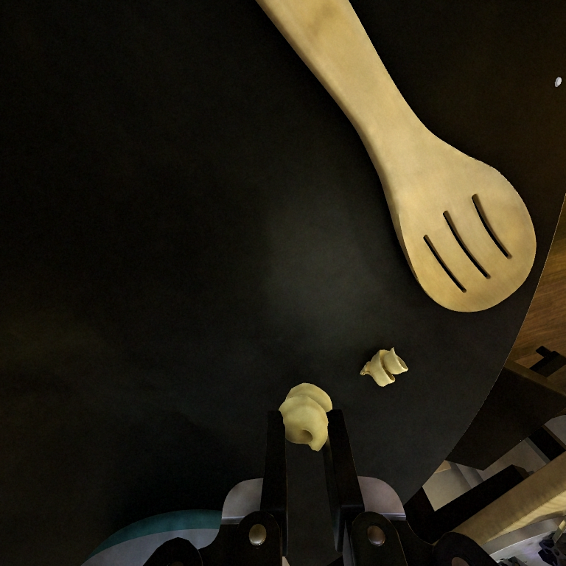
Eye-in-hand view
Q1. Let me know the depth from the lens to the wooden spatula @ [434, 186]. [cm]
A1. 12.4

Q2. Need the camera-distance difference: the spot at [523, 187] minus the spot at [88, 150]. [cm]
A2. 2.9

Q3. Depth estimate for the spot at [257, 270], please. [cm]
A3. 14.5

